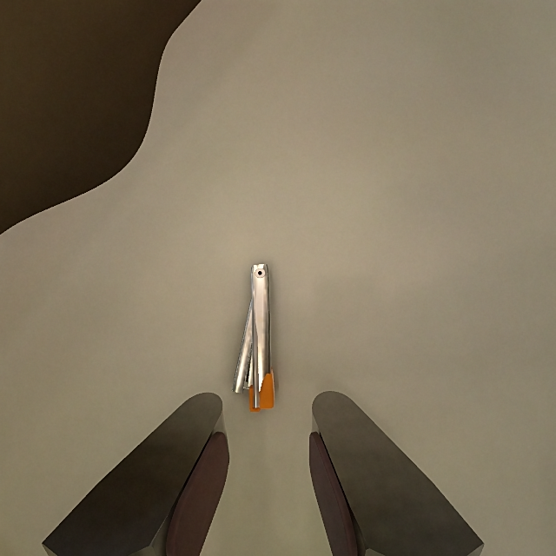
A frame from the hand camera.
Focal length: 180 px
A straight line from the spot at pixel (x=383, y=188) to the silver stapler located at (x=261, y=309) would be 0.141 m long.
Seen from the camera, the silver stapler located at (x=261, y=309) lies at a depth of 0.129 m.
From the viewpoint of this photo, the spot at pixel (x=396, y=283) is 0.146 m away.
